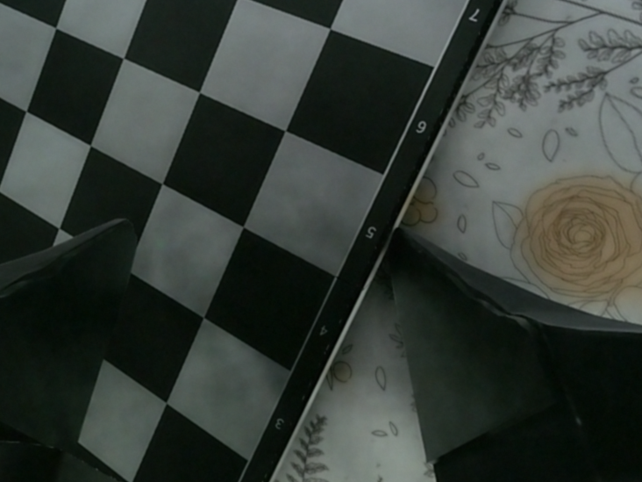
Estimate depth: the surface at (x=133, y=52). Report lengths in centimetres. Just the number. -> 16.5
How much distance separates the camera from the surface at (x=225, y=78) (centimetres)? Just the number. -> 15.6
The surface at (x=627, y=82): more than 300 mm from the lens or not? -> No.
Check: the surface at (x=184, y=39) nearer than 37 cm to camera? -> Yes.
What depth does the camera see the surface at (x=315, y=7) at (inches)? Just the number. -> 5.8
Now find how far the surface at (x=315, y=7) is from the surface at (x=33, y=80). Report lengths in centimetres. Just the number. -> 12.0
